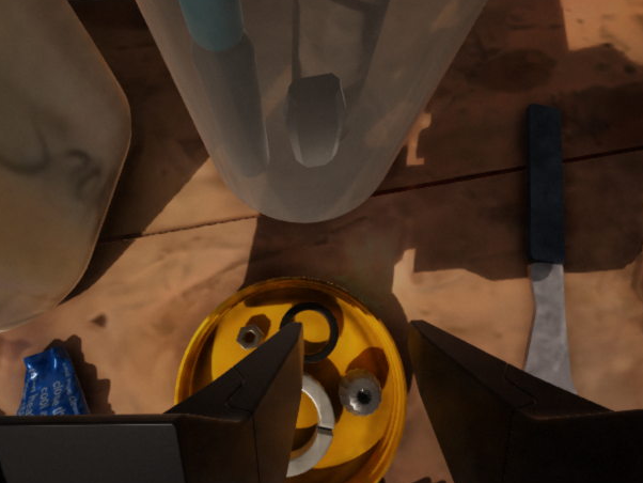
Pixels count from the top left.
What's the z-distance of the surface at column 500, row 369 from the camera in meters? 0.070
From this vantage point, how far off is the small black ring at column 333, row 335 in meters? 0.150
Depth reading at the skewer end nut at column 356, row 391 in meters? 0.137
